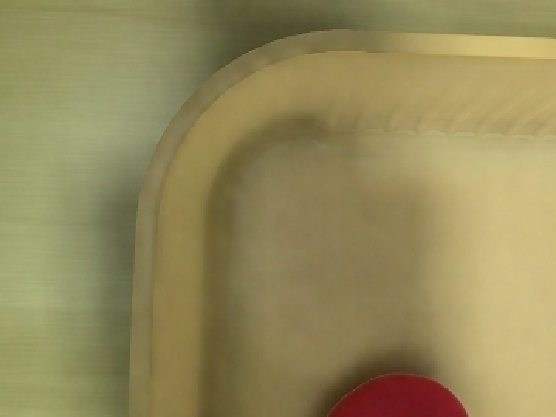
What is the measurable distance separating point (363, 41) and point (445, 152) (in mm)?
74

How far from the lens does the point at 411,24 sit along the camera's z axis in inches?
8.03

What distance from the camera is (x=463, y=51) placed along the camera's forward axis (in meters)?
0.14

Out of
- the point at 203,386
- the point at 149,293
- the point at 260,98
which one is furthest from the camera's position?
the point at 203,386

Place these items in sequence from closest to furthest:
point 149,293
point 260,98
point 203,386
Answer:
point 149,293 < point 260,98 < point 203,386

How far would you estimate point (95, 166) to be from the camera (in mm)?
199

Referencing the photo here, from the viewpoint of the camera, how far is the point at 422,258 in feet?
0.66

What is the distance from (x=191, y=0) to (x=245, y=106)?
0.06 meters

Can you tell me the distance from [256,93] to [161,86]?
0.06 meters

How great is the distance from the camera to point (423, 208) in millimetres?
202

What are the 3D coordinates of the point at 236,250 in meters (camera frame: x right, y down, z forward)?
(-0.015, 0.014, 0.199)

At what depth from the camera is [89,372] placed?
0.20 metres

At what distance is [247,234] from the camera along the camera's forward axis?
0.20 metres

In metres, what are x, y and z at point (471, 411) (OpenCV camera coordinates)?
(0.067, 0.071, 0.203)

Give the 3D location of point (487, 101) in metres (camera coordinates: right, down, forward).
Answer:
(0.064, -0.033, 0.176)

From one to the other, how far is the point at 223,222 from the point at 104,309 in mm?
52

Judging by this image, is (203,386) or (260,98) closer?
(260,98)

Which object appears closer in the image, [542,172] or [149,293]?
[149,293]

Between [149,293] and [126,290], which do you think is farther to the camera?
[126,290]

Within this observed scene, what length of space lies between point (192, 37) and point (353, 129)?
0.07 meters

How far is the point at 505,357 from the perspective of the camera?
203 millimetres

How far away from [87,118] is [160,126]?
1.00 inches

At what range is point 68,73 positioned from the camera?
198 mm
